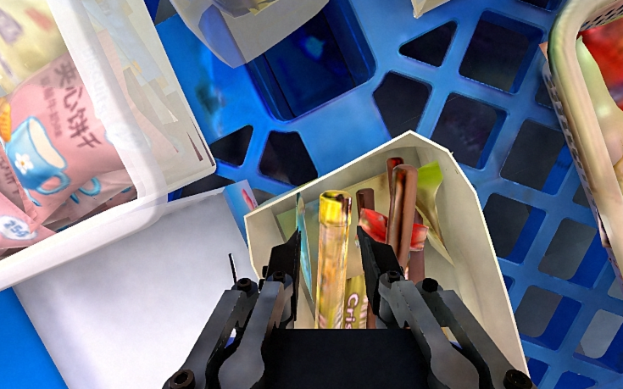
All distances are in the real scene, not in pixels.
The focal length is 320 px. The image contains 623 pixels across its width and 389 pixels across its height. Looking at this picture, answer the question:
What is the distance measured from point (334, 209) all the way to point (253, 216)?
6.1cm

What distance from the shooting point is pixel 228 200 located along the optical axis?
0.235 m

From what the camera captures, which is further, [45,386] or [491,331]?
[45,386]

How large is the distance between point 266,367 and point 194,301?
0.855 feet

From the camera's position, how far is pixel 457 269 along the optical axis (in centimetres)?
28.4

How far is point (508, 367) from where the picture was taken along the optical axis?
0.078 meters

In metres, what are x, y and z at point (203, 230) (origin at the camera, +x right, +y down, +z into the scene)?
(-0.103, 0.034, 0.306)

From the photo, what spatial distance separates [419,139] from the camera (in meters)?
0.196

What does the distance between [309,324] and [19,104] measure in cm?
26.0

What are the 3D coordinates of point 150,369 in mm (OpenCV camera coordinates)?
(-167, 181, 333)

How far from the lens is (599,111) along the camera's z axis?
211 mm

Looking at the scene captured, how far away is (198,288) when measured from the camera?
0.315 metres

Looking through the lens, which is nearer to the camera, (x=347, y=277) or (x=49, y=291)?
(x=347, y=277)

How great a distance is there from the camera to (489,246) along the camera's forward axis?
7.98 inches

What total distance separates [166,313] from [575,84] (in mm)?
380

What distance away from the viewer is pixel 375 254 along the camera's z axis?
0.471 ft

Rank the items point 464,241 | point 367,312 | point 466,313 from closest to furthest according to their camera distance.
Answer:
point 466,313 < point 464,241 < point 367,312
